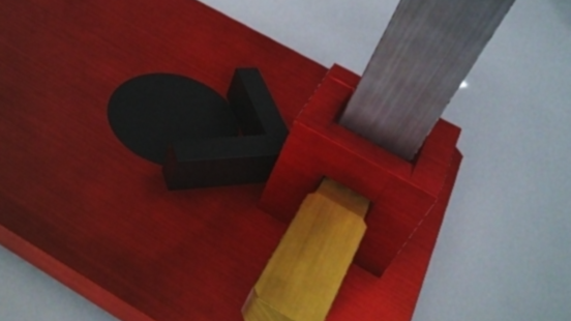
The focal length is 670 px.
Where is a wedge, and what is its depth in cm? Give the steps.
Position in the image: (278, 299)
Opposite edges: (277, 246), (342, 281)
Apparent size = sqrt((342 - 277)**2 + (281 - 246)**2) = 74 px
True size ~ 1.6 cm
Distance from the camera = focal length * true size / apparent size = 670 * 1.6 / 74 = 14.5 cm
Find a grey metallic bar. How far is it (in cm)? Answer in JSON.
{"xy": [439, 55], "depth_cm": 14.5}
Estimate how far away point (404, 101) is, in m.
0.15
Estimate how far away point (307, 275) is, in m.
0.14
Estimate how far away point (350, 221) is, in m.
0.16
